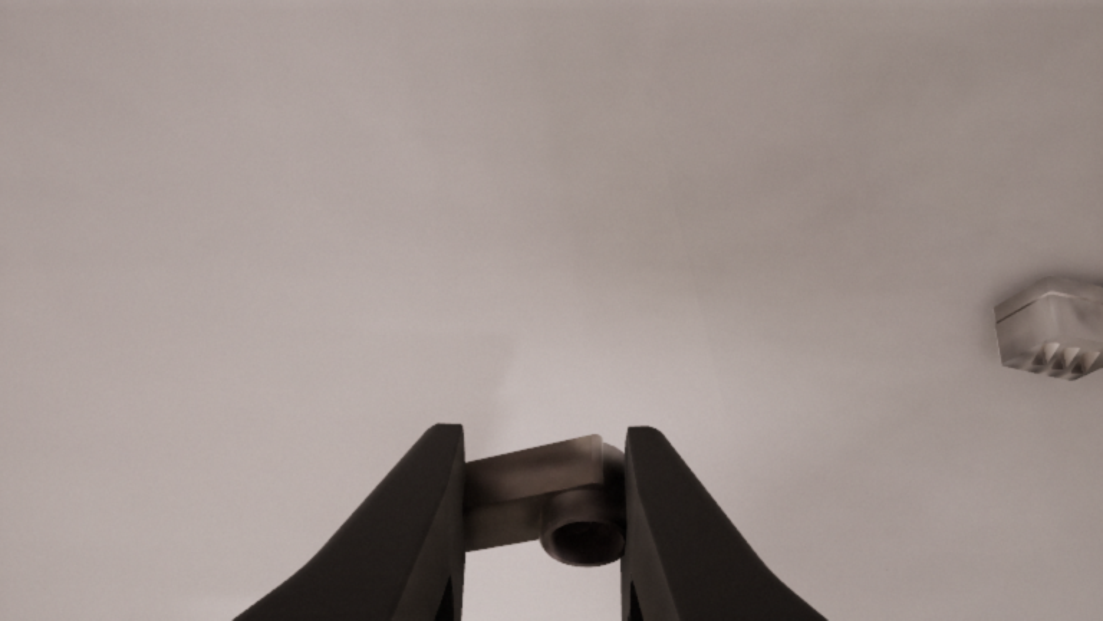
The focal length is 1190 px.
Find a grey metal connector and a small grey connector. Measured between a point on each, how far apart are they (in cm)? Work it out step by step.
Grey metal connector: pixel (583, 506), depth ≈ 11.0 cm
Small grey connector: pixel (1033, 327), depth ≈ 13.5 cm
Gap in the image plane ≈ 5.4 cm
Depth gap = 13.5 - 11.0 = 2.5 cm
Distance = √(gap in the image plane² + depth gap²) = √(5.4² + 2.5²) = 6.0 cm
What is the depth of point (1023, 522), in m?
0.207
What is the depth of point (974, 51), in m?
0.103
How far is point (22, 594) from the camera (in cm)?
26.5
